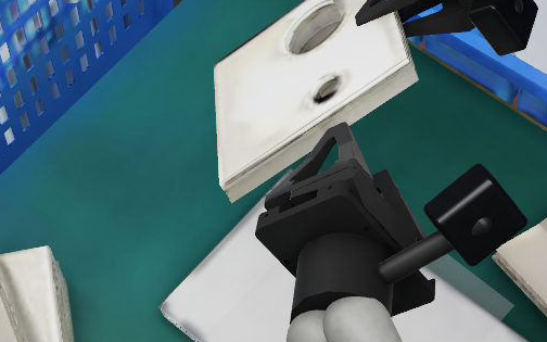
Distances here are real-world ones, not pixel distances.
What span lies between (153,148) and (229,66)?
128 millimetres

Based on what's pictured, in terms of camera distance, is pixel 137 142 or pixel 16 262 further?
pixel 137 142

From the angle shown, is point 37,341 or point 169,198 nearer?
point 37,341

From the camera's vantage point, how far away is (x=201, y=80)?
1168 millimetres

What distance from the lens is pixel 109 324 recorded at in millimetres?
1056

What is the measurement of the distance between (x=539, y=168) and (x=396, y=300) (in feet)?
1.217

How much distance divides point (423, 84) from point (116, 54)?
0.433 m

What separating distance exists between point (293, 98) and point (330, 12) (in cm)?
10.9

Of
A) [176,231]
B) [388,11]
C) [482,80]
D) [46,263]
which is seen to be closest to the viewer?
[388,11]

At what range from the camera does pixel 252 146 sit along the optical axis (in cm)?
93.6

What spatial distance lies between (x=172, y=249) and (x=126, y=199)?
0.062 m

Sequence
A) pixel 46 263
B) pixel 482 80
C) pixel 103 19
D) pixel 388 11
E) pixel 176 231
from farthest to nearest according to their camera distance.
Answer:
pixel 103 19 > pixel 482 80 > pixel 176 231 > pixel 46 263 > pixel 388 11

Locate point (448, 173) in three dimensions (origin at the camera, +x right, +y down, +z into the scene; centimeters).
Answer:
(14.9, 0.2, 111.9)

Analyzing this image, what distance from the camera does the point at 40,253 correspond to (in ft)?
3.327

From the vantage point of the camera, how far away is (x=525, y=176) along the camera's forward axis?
3.662ft

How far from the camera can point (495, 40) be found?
2.805 ft

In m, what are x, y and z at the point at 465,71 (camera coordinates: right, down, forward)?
(0.175, -0.091, 1.203)

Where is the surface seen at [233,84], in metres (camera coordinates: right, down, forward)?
(-0.031, -0.068, 1.022)

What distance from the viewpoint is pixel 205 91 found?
1.163 metres

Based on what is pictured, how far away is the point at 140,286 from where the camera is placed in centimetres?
107.2

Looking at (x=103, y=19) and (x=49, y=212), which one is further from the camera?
(x=103, y=19)

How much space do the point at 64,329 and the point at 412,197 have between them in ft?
1.024

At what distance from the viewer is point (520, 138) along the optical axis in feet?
3.722
